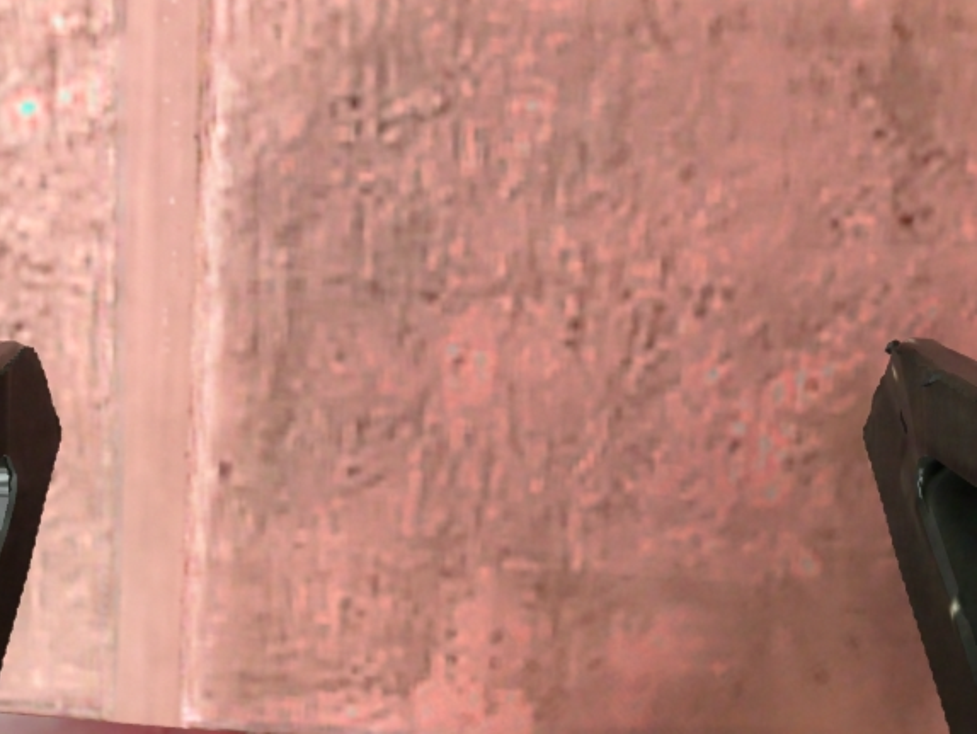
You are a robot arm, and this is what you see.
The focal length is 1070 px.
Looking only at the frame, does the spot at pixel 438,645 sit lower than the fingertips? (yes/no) Yes
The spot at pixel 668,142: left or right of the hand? Right
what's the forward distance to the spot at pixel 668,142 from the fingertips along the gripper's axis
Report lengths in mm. ~44 millimeters
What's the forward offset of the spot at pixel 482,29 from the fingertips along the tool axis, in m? ~0.050 meters
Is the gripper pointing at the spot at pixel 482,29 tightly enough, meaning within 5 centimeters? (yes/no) Yes
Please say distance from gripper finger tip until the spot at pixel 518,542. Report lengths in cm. ~4.8 centimeters
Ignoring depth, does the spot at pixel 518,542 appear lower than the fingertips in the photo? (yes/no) Yes
